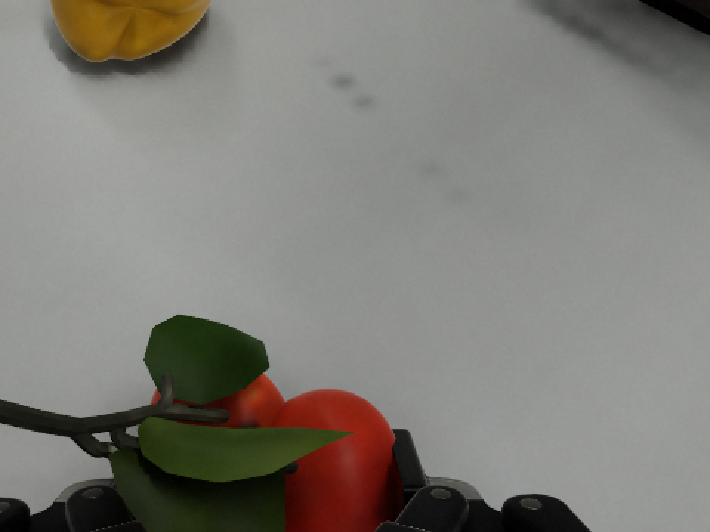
Query: Quick one: depth of pixel (370,300)? Round it. Spell it out.
Result: Twenty-eight centimetres.
Query: Quick one: depth of pixel (508,333)? Round it. Spell it out.
Result: Twenty-seven centimetres.
Query: Quick one: depth of pixel (491,194)? Round it. Spell it out.
Result: Thirty-two centimetres.
Query: Quick one: depth of pixel (219,73)? Round it. Spell it out.
Result: Thirty-six centimetres.
